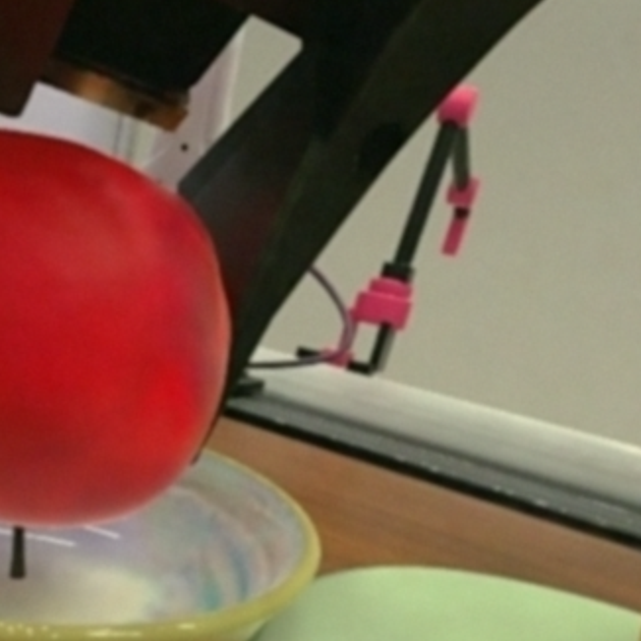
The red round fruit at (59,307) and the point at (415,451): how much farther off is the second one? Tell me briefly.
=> It's 0.42 m farther away.
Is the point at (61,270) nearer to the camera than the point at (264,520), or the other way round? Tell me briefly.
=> Closer: the point at (61,270)
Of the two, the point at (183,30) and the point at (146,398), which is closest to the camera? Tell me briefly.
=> That would be the point at (146,398).
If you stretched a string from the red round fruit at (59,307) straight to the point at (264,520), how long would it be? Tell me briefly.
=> Straight line: 0.08 m.
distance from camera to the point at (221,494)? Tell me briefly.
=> Depth: 0.17 m.
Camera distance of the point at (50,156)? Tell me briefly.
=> 0.10 m from the camera.
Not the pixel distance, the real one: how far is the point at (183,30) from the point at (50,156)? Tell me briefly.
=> Roughly 0.07 m in a straight line.
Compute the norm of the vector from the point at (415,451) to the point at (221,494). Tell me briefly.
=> Roughly 0.37 m in a straight line.
